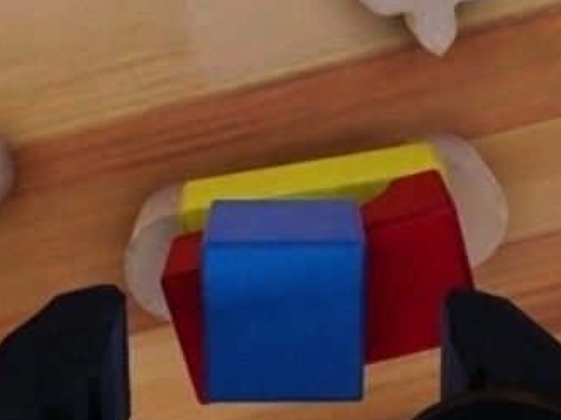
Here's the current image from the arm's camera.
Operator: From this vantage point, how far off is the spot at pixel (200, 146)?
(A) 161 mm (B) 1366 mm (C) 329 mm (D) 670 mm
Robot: C
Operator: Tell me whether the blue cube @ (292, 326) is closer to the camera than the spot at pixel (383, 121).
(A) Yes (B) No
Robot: A
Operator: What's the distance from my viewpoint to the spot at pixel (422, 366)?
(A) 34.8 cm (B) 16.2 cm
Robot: A
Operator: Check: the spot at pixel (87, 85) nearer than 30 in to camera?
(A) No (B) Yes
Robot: B
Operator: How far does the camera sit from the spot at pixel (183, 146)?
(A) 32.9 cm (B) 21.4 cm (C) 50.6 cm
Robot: A
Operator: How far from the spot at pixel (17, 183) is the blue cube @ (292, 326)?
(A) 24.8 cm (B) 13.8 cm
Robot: B
